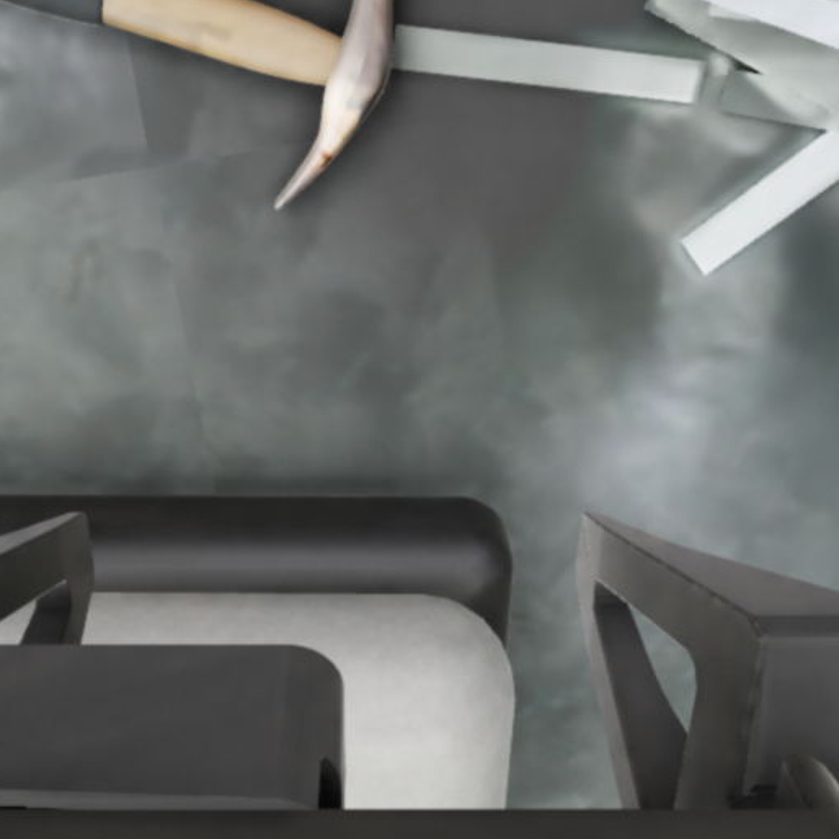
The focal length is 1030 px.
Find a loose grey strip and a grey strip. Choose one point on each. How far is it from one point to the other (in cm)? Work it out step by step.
Loose grey strip: pixel (661, 84), depth ≈ 46.4 cm
Grey strip: pixel (754, 103), depth ≈ 46.7 cm
Difference across the image ≈ 4.4 cm
Depth difference = 46.7 - 46.4 = 0.3 cm
Distance = sqrt(difference across the image^2 + depth difference^2) = sqrt(4.4^2 + 0.3^2) = 4.4 cm
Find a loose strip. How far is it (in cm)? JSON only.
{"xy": [771, 190], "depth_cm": 48.6}
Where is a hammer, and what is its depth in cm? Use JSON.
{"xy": [170, 13], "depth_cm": 43.1}
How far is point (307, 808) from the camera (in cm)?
9.0
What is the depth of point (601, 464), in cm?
55.8
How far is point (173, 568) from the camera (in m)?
0.475
